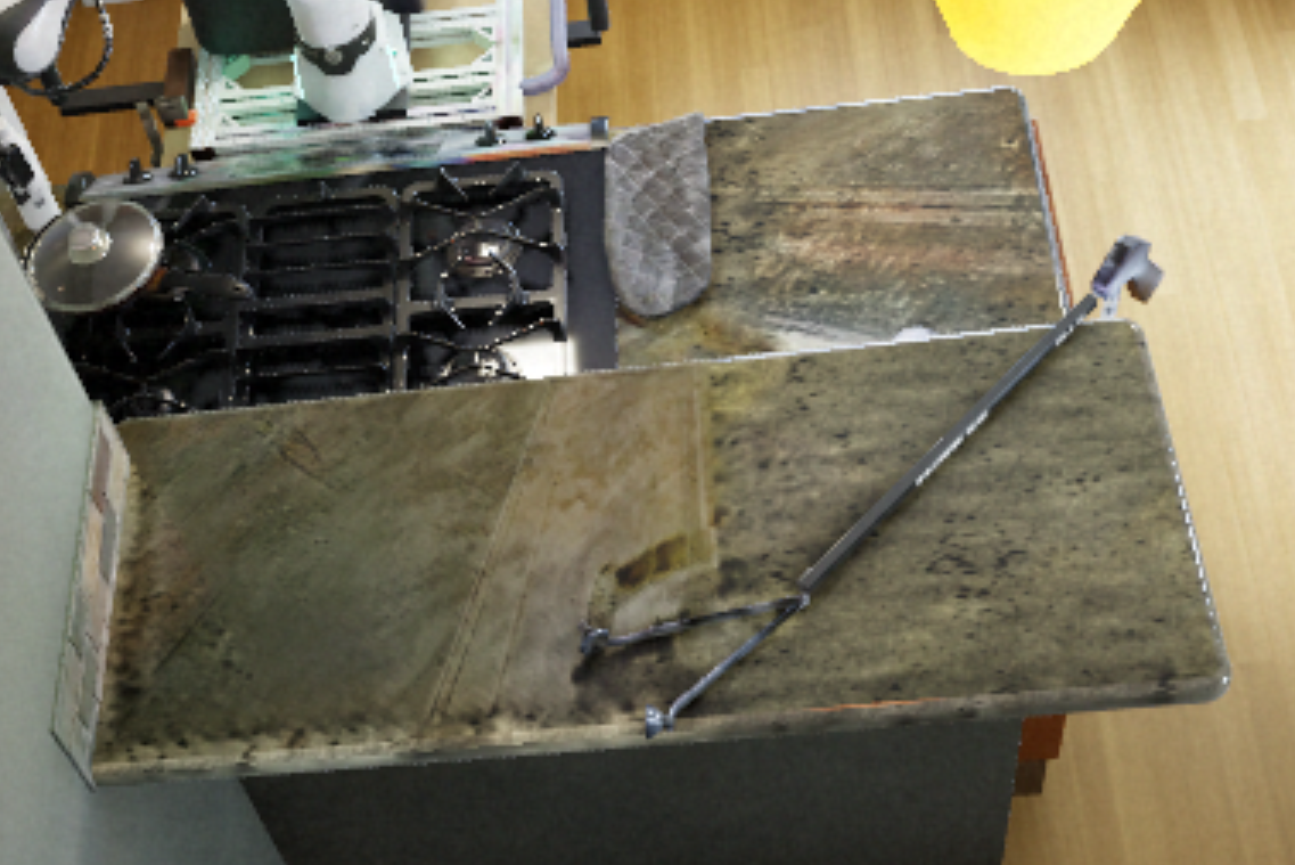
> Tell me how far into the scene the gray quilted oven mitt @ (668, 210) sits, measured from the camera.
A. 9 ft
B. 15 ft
A
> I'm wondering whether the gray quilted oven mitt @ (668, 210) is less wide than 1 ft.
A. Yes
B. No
A
